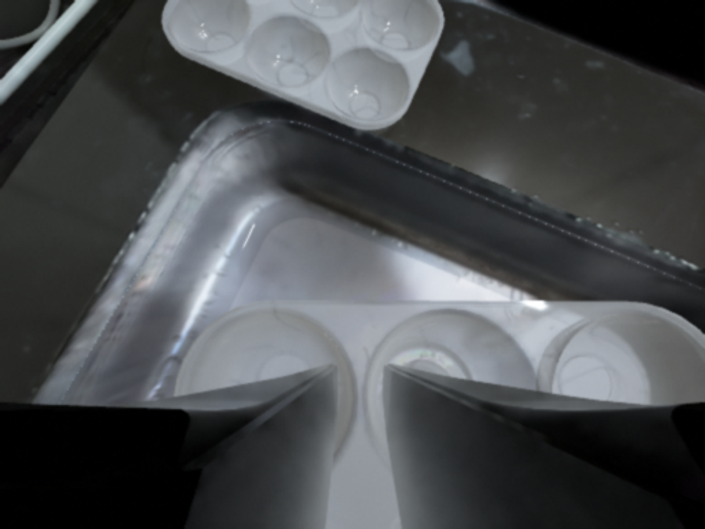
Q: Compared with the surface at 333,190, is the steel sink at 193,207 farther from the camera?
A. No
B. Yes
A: A. No
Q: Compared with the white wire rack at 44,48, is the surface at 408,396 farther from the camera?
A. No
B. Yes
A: A. No
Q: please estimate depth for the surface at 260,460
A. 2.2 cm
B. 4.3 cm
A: A. 2.2 cm
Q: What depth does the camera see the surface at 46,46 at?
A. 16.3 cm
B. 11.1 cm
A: A. 16.3 cm
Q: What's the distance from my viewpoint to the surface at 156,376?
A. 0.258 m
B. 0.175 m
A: A. 0.258 m
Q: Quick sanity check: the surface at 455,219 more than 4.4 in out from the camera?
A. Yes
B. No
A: A. Yes
